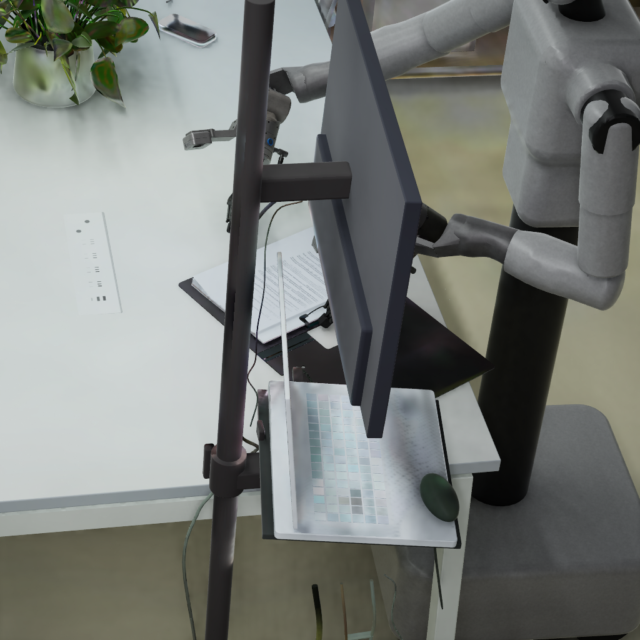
Question: Need depth of the laptop @ (345, 480) from the camera. Tell me briefly.
Answer: 8.9 ft, roughly.

Question: Which of the two, the dark green ellipsoid @ (435, 494) or the green plant @ (72, 68), is further from the camera? Tell me briefly.
Answer: Probably the green plant.

Question: Depth comparison between pixel (639, 540) and pixel (575, 92): which is farther? Tell me briefly.
Answer: Pixel (639, 540) is deeper.

Question: Determine whether pixel (415, 381) or pixel (188, 72) is closer to the camera. Tell me briefly.
Answer: Pixel (415, 381) is closer to the camera.

